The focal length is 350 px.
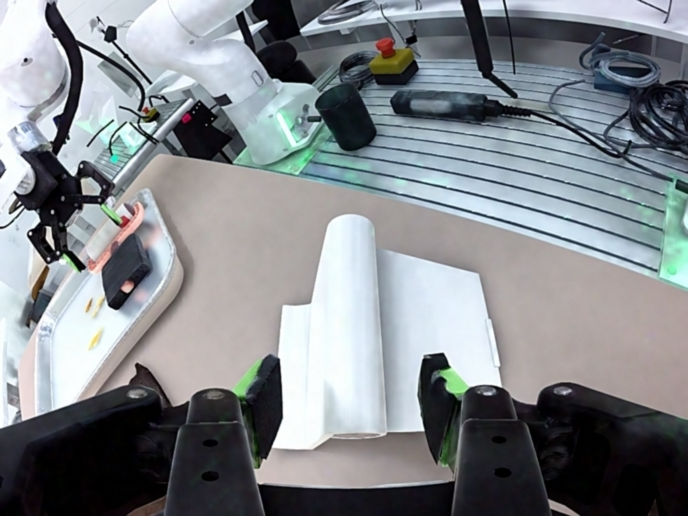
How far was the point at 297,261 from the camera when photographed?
299mm

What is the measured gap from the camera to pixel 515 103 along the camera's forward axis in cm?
50.1

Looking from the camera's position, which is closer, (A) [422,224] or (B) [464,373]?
(B) [464,373]

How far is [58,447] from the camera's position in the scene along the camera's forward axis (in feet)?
0.13

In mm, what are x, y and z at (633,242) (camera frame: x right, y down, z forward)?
(338, -18, 303)

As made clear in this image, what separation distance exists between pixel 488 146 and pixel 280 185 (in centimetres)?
31.9

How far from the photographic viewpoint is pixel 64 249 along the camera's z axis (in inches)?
14.79

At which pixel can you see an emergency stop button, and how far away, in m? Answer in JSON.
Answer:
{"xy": [402, 60], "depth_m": 0.623}

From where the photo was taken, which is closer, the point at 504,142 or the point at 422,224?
the point at 422,224

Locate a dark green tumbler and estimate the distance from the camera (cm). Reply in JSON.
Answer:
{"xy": [350, 107], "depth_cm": 53.1}

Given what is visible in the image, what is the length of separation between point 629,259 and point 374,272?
0.34 m

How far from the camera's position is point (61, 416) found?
4.7 centimetres

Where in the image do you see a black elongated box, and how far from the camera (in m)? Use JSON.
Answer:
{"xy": [474, 111], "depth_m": 0.494}

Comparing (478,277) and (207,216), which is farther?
(207,216)

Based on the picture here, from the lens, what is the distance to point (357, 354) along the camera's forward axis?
134 millimetres

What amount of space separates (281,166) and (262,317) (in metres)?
0.44

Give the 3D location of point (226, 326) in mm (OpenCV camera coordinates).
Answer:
(-105, 62, 292)

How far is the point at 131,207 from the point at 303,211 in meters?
0.33

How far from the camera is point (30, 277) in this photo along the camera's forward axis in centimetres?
108.1

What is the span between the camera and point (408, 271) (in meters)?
0.20
